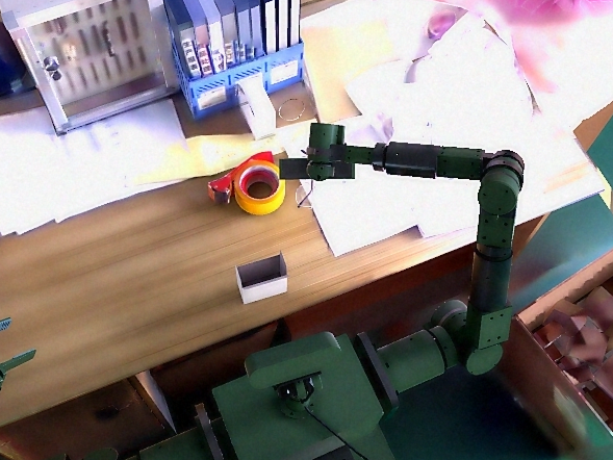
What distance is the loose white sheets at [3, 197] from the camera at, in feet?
5.5 feet

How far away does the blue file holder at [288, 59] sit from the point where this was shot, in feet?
5.7 feet

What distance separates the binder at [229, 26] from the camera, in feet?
5.2 feet

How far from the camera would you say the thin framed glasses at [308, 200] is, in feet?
5.5 feet

